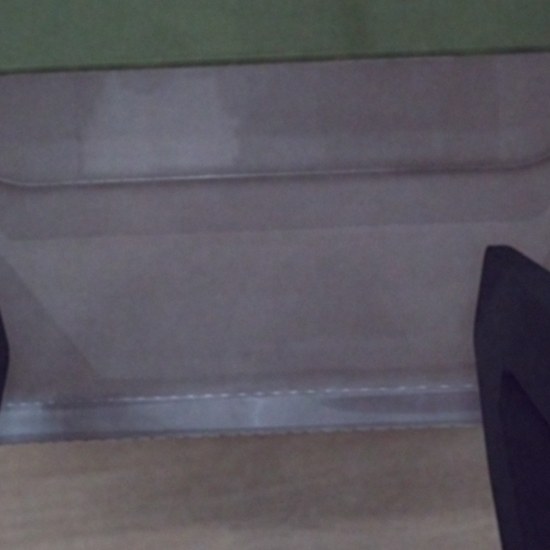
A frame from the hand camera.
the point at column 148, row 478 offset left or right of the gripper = Left by 2.5 centimetres.
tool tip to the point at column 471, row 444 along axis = 4.5 centimetres.
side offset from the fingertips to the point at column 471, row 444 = Right by 4.3 centimetres.
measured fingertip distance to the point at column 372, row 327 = 3.3 centimetres.
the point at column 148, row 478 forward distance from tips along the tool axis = 4.1 centimetres.
